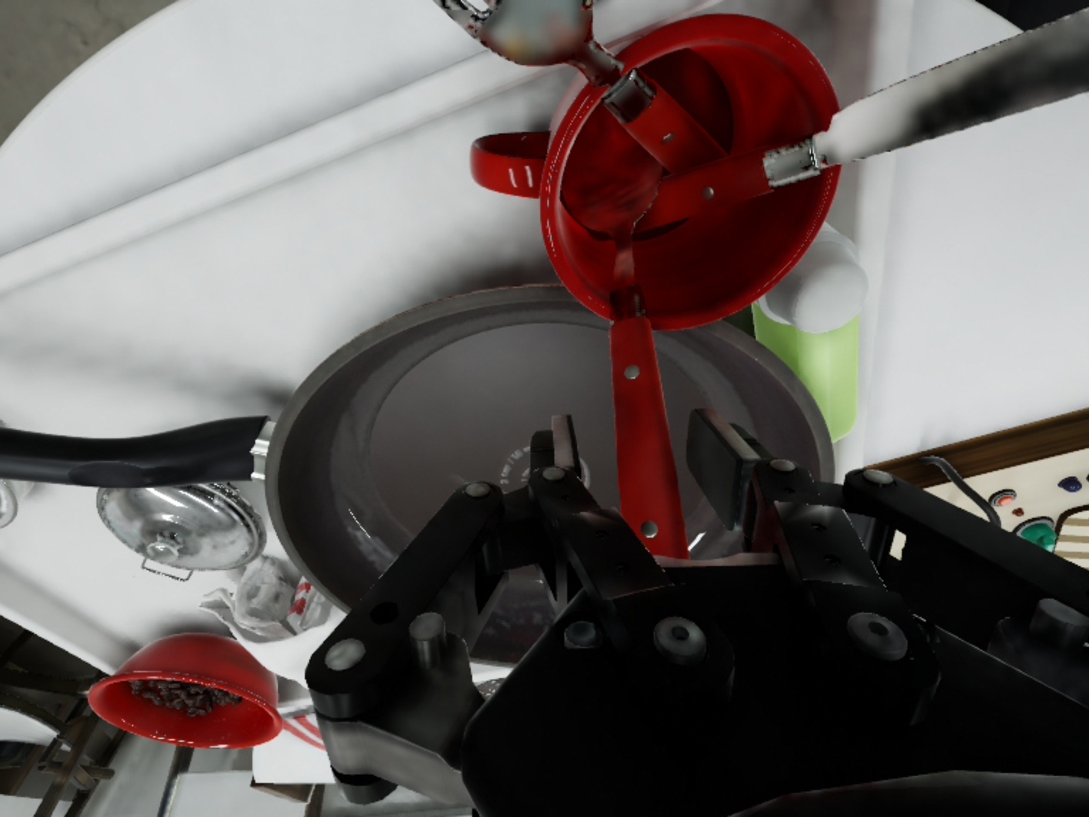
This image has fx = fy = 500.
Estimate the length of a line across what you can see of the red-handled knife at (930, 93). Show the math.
Real span ≈ 1.6 cm
Endpoints: (923, 71), (943, 135)
Span in pixels = √((943 − 923)² + (135 − 71)²) = 67 px
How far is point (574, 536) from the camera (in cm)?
9.2
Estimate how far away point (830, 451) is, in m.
0.25
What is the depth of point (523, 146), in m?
0.20
